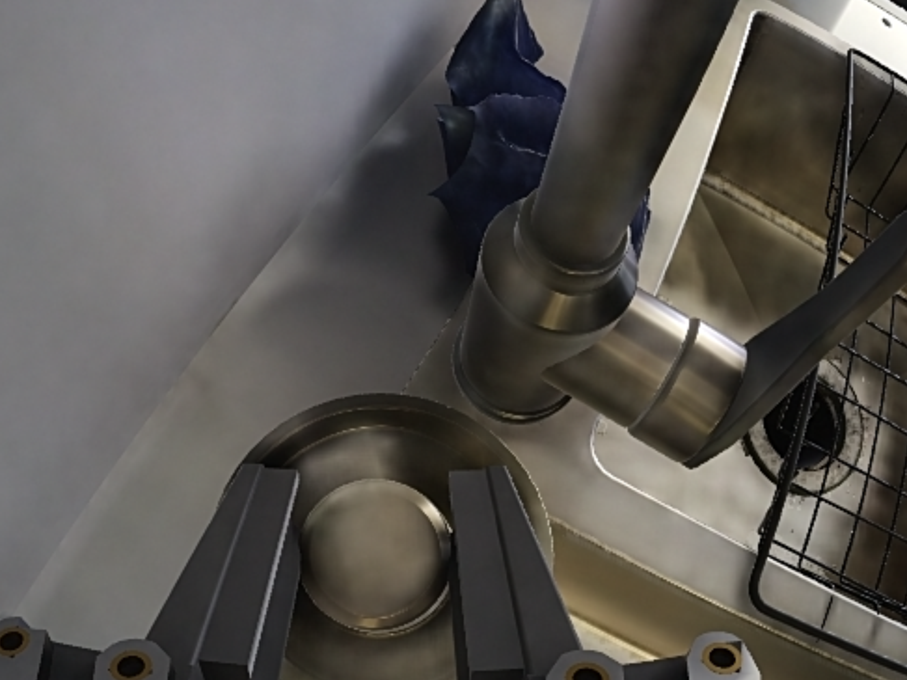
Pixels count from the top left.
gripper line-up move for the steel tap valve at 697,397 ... right 3.4 inches / up 0.4 inches
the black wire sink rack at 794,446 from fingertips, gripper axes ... right 6.3 inches / down 1.3 inches / forward 2.7 inches
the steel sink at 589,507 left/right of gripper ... right
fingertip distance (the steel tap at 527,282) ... 2.6 inches
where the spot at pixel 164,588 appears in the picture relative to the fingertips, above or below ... below
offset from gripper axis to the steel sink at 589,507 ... right 2.8 inches / down 1.9 inches
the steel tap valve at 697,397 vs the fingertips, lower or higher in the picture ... higher
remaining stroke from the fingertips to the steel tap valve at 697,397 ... 1.2 inches
